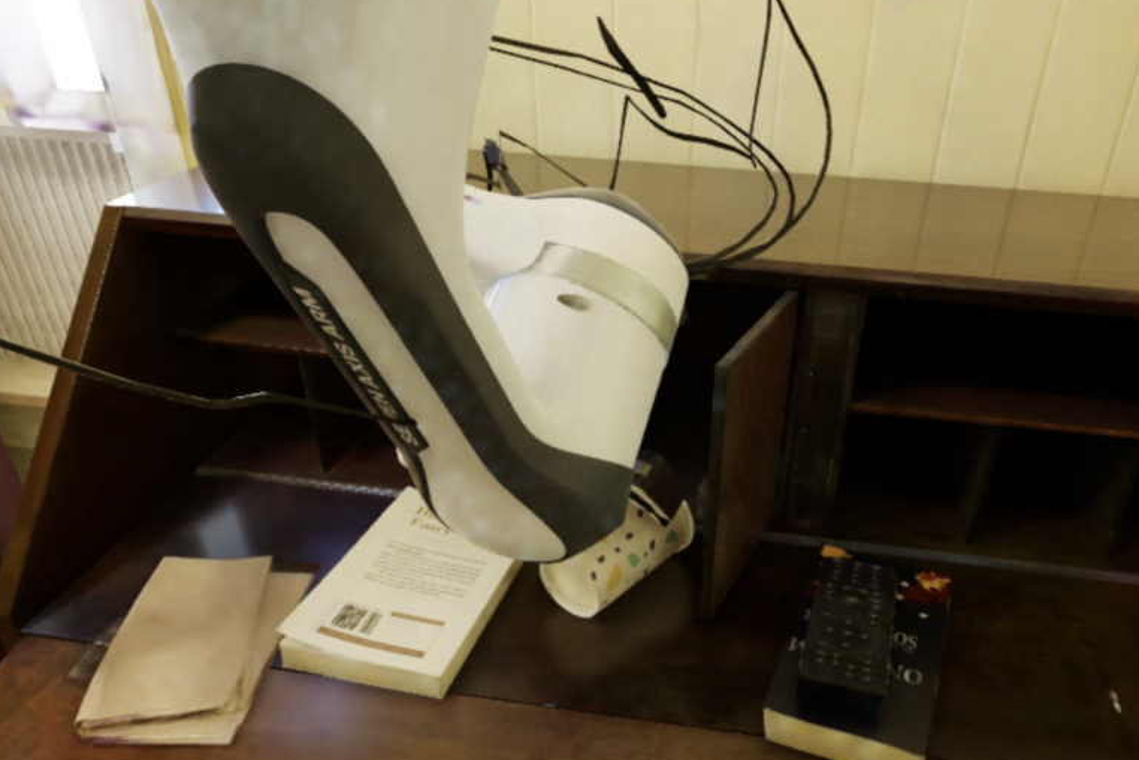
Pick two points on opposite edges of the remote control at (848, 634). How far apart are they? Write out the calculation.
Physical size ≈ 5.7 cm
Endpoints: (808, 627), (890, 643)
Size in pixels = √((890 - 808)² + (643 - 627)²) = 84 px
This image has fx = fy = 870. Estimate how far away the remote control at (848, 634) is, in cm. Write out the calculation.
Distance = focal length · physical size / size in pixels = 870 · 5.7 / 84 = 59.0 cm
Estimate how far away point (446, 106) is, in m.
0.25
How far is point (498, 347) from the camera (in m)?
0.31
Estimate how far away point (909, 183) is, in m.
0.86
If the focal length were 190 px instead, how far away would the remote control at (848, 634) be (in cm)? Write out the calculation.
Distance = focal length · physical size / size in pixels = 190 · 5.7 / 84 = 12.9 cm
